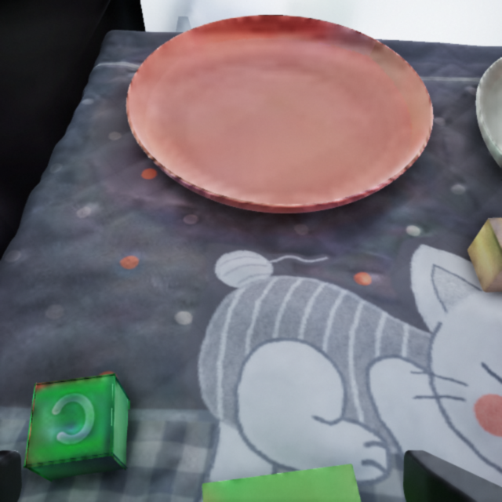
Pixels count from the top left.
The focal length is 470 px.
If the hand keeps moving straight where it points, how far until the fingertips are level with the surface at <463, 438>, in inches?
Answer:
Around 4 inches forward.
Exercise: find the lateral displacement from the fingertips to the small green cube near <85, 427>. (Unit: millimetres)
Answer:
For the small green cube near <85, 427>: 54 millimetres to the left.
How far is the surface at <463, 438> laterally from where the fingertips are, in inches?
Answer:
From here, 4 inches to the right.
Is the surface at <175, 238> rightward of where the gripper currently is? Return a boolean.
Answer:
False
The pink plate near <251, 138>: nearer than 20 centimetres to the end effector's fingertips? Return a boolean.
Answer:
False
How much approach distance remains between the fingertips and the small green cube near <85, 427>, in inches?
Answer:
Roughly 3 inches.
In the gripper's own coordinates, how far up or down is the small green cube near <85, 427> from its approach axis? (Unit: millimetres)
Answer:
The TCP, moving up or down in the tool frame to center on the small green cube near <85, 427>, needs to go 21 millimetres down.
